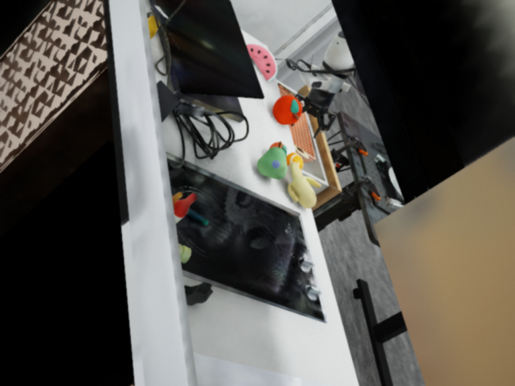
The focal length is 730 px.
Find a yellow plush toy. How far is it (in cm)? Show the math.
Position in the image: (302, 194)
Edges: (291, 196), (308, 176)
Apparent size = sqrt((308 - 291)^2 + (196 - 176)^2) = 26 px
Actual size ≈ 7.2 cm
Distance = focal length * actual size / apparent size = 730 * 7.2 / 26 = 202.2 cm
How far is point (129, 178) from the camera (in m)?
1.452
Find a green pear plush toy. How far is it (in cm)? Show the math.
Position in the image: (278, 165)
Edges: (261, 174), (286, 156)
Apparent size = sqrt((286 - 261)^2 + (174 - 156)^2) = 31 px
Actual size ≈ 8.2 cm
Distance = focal length * actual size / apparent size = 730 * 8.2 / 31 = 193.1 cm
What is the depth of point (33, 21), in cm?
208.4
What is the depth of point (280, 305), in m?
1.614
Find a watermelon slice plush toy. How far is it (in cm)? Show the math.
Position in the image: (260, 51)
Edges: (252, 42), (275, 77)
Apparent size = sqrt((275 - 252)^2 + (77 - 42)^2) = 42 px
Actual size ≈ 12.3 cm
Distance = focal length * actual size / apparent size = 730 * 12.3 / 42 = 213.8 cm
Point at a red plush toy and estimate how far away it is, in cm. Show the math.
Position in the image: (290, 113)
Edges: (276, 120), (297, 99)
Apparent size = sqrt((297 - 276)^2 + (120 - 99)^2) = 30 px
Actual size ≈ 8.4 cm
Distance = focal length * actual size / apparent size = 730 * 8.4 / 30 = 204.4 cm
